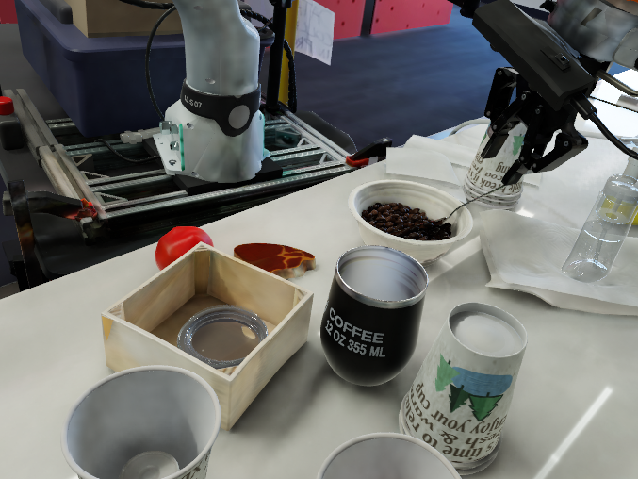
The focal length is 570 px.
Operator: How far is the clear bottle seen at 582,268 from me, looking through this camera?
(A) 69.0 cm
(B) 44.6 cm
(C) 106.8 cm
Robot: A
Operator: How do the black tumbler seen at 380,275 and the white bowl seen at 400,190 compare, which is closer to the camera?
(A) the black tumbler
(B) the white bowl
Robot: A
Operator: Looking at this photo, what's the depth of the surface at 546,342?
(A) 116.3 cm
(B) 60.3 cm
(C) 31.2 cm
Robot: B
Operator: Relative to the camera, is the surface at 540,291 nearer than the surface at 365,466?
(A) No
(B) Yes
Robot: A
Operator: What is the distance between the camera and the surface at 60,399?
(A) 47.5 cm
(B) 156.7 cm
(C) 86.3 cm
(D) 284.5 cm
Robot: A
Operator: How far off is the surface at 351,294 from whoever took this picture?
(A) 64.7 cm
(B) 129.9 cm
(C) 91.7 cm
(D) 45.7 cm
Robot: D
